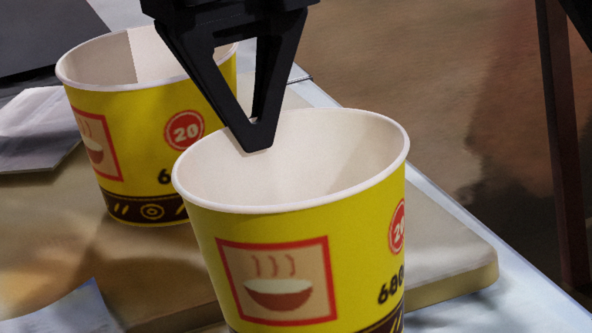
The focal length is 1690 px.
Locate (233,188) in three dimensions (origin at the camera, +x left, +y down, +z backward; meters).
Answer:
(0.031, 0.011, -0.852)

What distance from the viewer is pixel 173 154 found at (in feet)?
3.337

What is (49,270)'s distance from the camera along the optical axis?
100.6 cm

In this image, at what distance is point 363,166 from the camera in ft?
2.782

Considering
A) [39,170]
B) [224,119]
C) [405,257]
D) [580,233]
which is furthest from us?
[580,233]

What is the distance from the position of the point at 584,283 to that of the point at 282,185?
73.04 inches

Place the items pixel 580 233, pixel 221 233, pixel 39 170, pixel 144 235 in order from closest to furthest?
pixel 221 233, pixel 144 235, pixel 39 170, pixel 580 233

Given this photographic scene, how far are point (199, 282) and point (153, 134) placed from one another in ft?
0.330

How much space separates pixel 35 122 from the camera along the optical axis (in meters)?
1.236

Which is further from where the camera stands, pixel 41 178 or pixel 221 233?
pixel 41 178

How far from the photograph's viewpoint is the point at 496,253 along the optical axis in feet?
3.117

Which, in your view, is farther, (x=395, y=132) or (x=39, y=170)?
(x=39, y=170)

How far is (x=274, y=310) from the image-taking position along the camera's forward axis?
786 mm

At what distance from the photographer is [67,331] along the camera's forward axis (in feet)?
3.017

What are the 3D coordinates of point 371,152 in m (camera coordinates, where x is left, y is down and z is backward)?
(-0.038, -0.007, -0.841)

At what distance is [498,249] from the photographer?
3.246ft

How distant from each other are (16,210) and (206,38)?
13.12 inches

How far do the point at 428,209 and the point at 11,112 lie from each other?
398mm

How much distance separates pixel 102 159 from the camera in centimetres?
103.2

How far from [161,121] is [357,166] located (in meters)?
0.192

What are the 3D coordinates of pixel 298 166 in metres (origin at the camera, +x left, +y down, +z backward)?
(-0.001, 0.000, -0.861)

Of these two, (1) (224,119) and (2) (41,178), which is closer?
(1) (224,119)

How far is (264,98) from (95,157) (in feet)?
0.737
